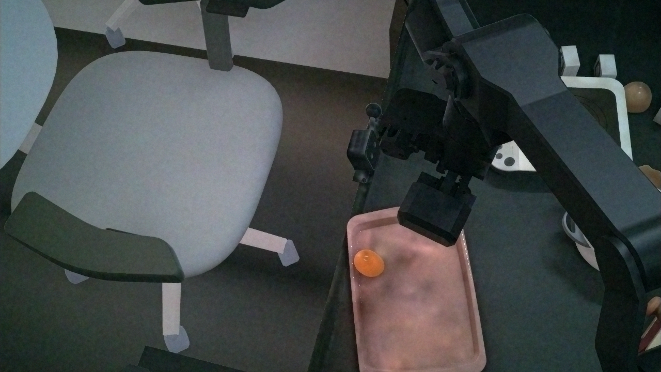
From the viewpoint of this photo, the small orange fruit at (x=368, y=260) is 31 inches away.
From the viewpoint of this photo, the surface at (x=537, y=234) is 32 inches away.
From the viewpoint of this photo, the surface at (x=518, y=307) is 31 inches away.
